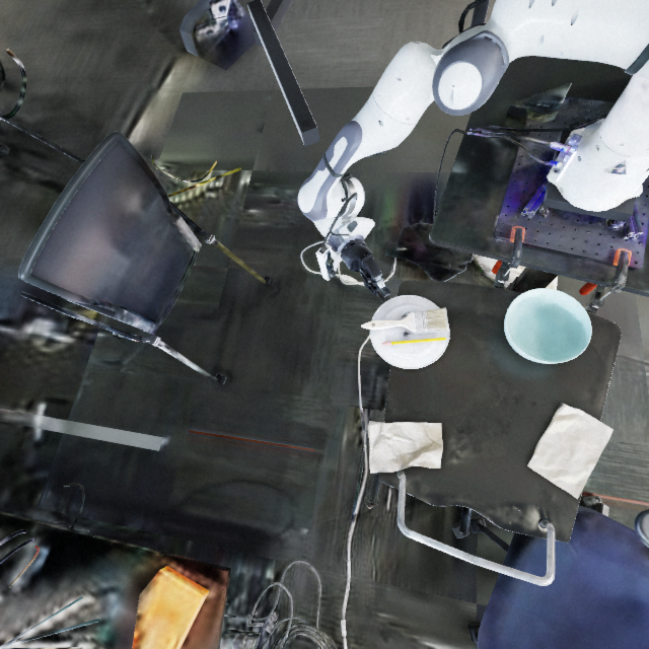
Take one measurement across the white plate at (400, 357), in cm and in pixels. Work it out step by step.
Physical size ≈ 16.8 cm
Edge pixels: (372, 343), (443, 353)
Size in pixels = √((443 − 372)² + (353 − 343)²) = 72 px
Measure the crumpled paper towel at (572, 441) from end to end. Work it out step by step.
Physical size ≈ 16.5 cm
Edge pixels: (551, 482), (588, 414)
Size in pixels = √((588 − 551)² + (482 − 414)²) = 77 px
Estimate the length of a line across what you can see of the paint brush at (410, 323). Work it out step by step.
Physical size ≈ 19.1 cm
Edge pixels: (368, 329), (448, 319)
Size in pixels = √((448 − 368)² + (329 − 319)²) = 81 px
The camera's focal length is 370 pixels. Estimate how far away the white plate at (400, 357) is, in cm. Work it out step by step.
Distance from the camera = focal length × physical size ÷ size in pixels = 370 × 16.8 ÷ 72 = 86.3 cm
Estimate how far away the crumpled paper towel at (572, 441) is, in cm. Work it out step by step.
Distance from the camera = focal length × physical size ÷ size in pixels = 370 × 16.5 ÷ 77 = 79.3 cm
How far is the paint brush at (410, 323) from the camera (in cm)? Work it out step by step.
Distance from the camera = focal length × physical size ÷ size in pixels = 370 × 19.1 ÷ 81 = 87.2 cm
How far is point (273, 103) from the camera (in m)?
2.203
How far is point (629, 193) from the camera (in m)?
0.768
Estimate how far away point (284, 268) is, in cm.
182.0
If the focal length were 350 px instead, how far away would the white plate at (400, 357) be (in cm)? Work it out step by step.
Distance from the camera = focal length × physical size ÷ size in pixels = 350 × 16.8 ÷ 72 = 81.7 cm
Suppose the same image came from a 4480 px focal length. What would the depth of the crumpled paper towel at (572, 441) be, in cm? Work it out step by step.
Distance from the camera = focal length × physical size ÷ size in pixels = 4480 × 16.5 ÷ 77 = 960.0 cm
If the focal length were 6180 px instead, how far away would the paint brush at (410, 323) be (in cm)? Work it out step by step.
Distance from the camera = focal length × physical size ÷ size in pixels = 6180 × 19.1 ÷ 81 = 1457.3 cm
